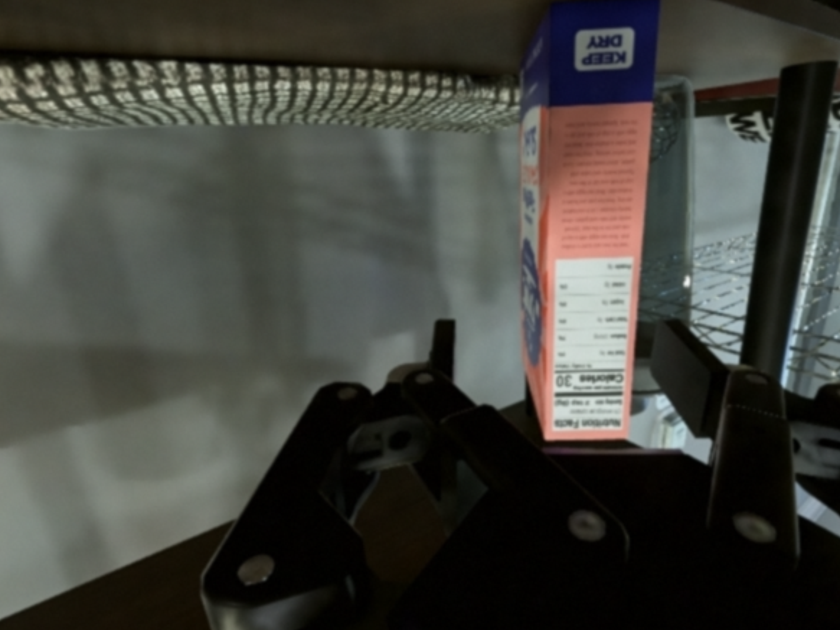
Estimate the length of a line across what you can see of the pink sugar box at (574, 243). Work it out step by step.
Real size ≈ 16.4 cm
Edges: (560, 439), (592, 0)
Size in the image = sqrt((592 - 560)^2 + (439 - 0)^2) = 440 px
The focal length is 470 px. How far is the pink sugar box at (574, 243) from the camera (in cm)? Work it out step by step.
Distance = focal length * real size / size in the image = 470 * 16.4 / 440 = 17.5 cm
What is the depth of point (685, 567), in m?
0.072
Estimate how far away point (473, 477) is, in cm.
10.0
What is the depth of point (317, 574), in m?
0.070
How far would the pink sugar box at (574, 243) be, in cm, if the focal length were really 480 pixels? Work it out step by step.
Distance = focal length * real size / size in the image = 480 * 16.4 / 440 = 17.9 cm
